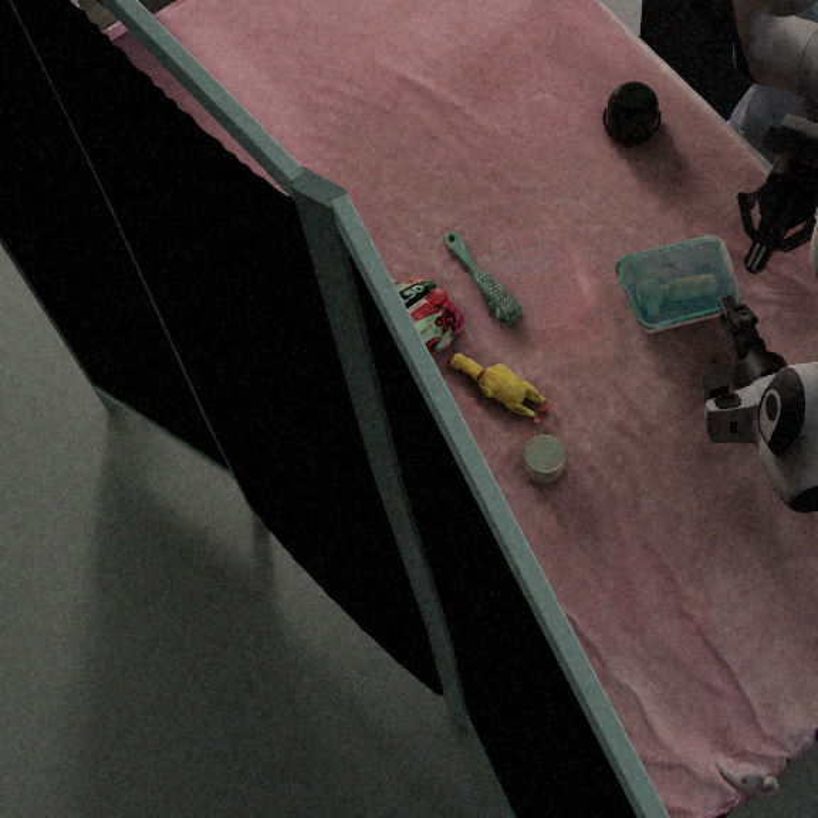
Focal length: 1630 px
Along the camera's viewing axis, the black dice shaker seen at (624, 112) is 7 ft out.
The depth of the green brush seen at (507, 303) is 7 ft.
